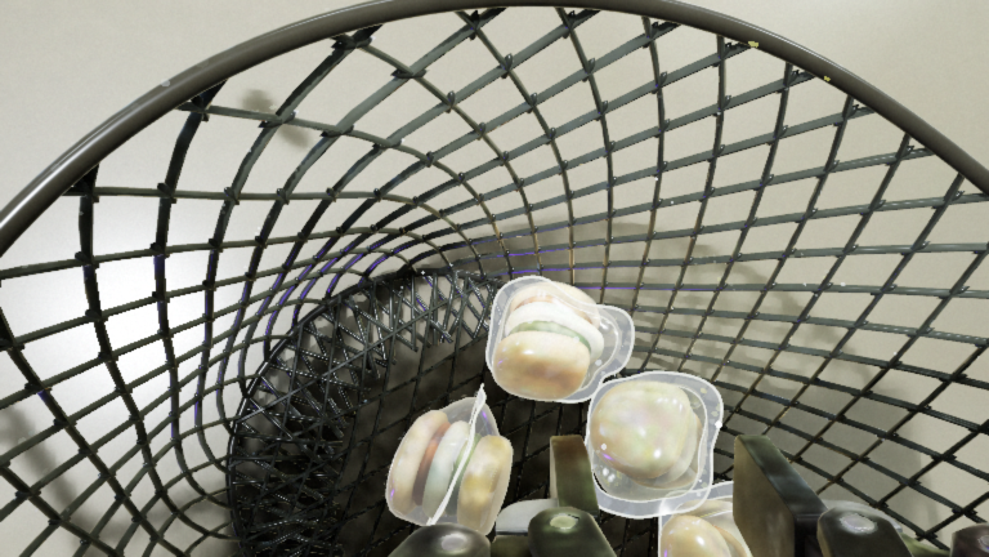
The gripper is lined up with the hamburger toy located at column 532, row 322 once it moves 1.1in left and 1.4in up.
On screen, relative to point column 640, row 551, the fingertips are higher.
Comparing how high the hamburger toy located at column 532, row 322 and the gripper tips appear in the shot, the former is higher.
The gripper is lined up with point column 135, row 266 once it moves 5.2in left and 1.8in up.
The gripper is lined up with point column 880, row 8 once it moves 3.7in right and 5.0in up.
